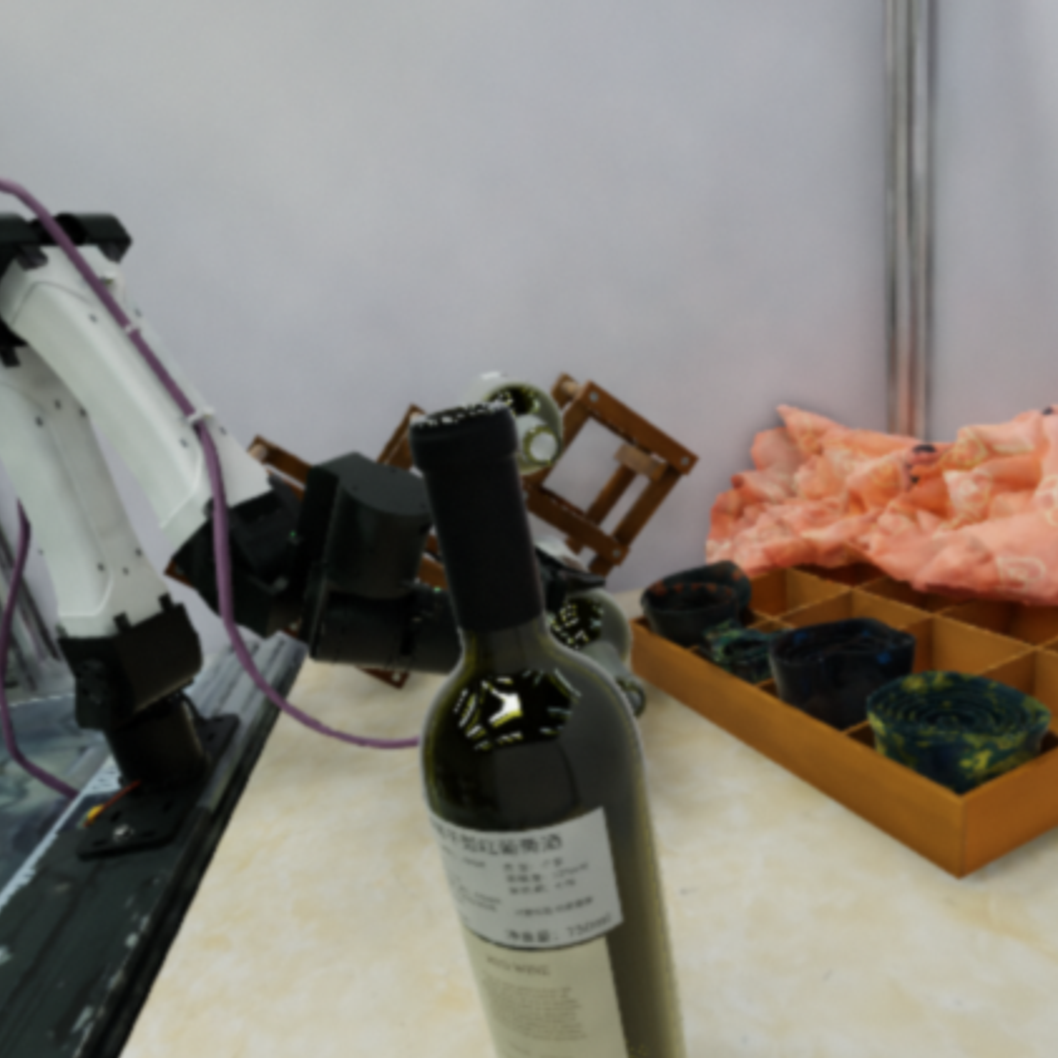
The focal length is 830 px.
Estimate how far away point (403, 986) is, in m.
0.438
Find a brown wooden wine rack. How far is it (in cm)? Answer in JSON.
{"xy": [629, 423], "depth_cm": 73.5}
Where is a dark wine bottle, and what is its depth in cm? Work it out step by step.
Position in the image: (506, 845)
Edges: (430, 819), (647, 786)
Size in pixels = √((647 - 430)² + (819 - 786)²) = 219 px
True size ≈ 7.0 cm
Depth = focal length · true size / size in pixels = 830 · 7.0 / 219 = 26.5 cm
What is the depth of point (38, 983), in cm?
48.2
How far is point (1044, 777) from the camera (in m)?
0.441
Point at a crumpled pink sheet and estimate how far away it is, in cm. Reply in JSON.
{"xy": [873, 498], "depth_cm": 75.6}
